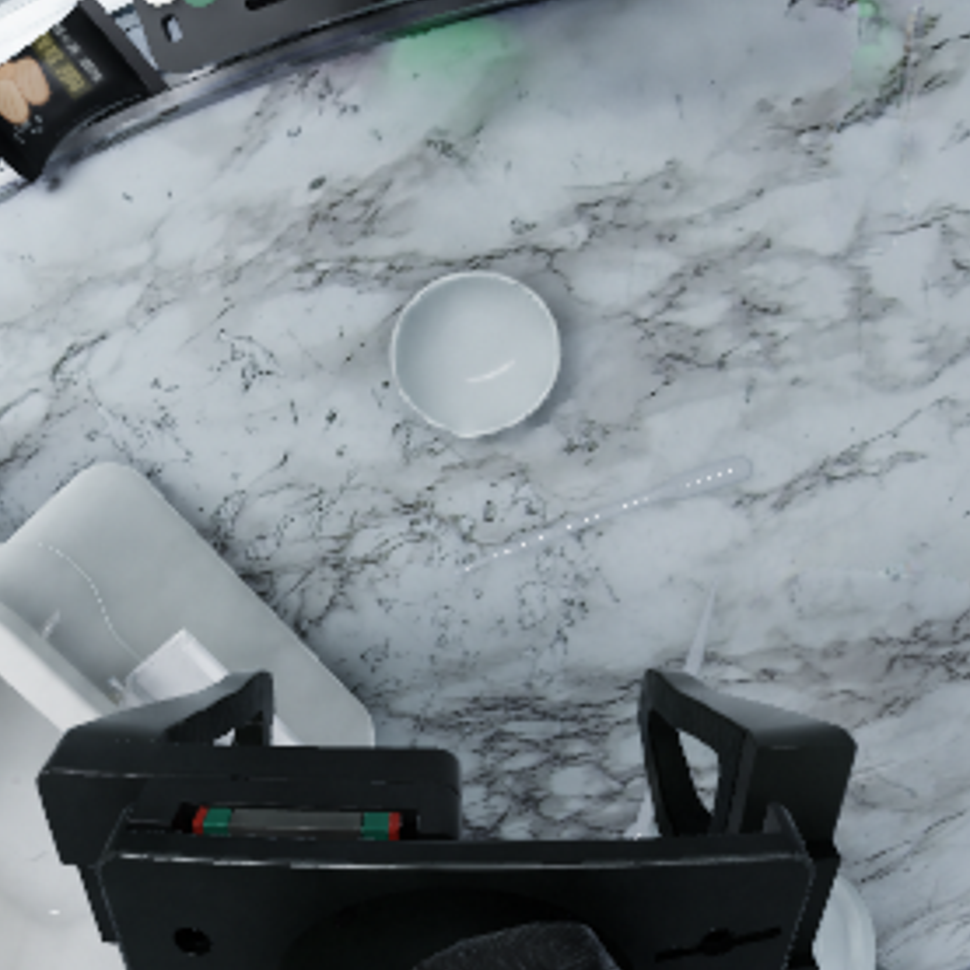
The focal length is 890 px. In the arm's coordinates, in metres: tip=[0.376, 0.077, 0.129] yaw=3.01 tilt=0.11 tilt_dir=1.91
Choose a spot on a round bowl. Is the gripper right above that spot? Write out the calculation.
Round bowl: pixel (470, 379)
Where the gripper would land: (440, 444)
Error right in the picture: about 0.013 m
Error up in the picture: about 0.029 m
Picture right, in the arm's axes = (cos(yaw), sin(yaw)) = (cos(3.01), sin(3.01)) = (-0.991, 0.131)
Picture up, in the arm's axes = (-sin(yaw), cos(yaw)) = (-0.131, -0.991)
Move = error right * picture right + error up * picture up = 0.013 * (-0.991, 0.131) + 0.029 * (-0.131, -0.991) = (-0.017, -0.027) m
Goal = tip + move = (0.376, 0.077) + (-0.017, -0.027) = (0.359, 0.050) m
Length of the move = sqrt((-0.017)^2 + (-0.027)^2) = 0.032 m
Lined up (within 0.02 m)? 0.032 >= 0.02, so no
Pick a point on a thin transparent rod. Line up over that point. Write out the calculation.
Thin transparent rod: pixel (733, 474)
Where the gripper would land: (440, 444)
Error right in the picture: about 0.125 m
Error up in the picture: about -0.009 m
Picture right, in the arm's axes = (cos(yaw), sin(yaw)) = (cos(3.01), sin(3.01)) = (-0.991, 0.131)
Picture up, in the arm's axes = (-sin(yaw), cos(yaw)) = (-0.131, -0.991)
Move = error right * picture right + error up * picture up = 0.125 * (-0.991, 0.131) + (-0.009) * (-0.131, -0.991) = (-0.123, 0.025) m
Goal = tip + move = (0.376, 0.077) + (-0.123, 0.025) = (0.253, 0.102) m
Length of the move = sqrt((-0.123)^2 + 0.025^2) = 0.126 m
Already lined up (within 0.02 m)? 0.126 >= 0.02, so no
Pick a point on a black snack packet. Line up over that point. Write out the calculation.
Black snack packet: pixel (22, 85)
Where the gripper would land: (440, 444)
Error right in the picture: about -0.151 m
Error up in the picture: about 0.161 m
Picture right, in the arm's axes = (cos(yaw), sin(yaw)) = (cos(3.01), sin(3.01)) = (-0.991, 0.131)
Picture up, in the arm's axes = (-sin(yaw), cos(yaw)) = (-0.131, -0.991)
Move = error right * picture right + error up * picture up = -0.151 * (-0.991, 0.131) + 0.161 * (-0.131, -0.991) = (0.129, -0.179) m
Goal = tip + move = (0.376, 0.077) + (0.129, -0.179) = (0.505, -0.102) m
Length of the move = sqrt(0.129^2 + (-0.179)^2) = 0.221 m
Already lined up (within 0.02 m)? 0.221 >= 0.02, so no
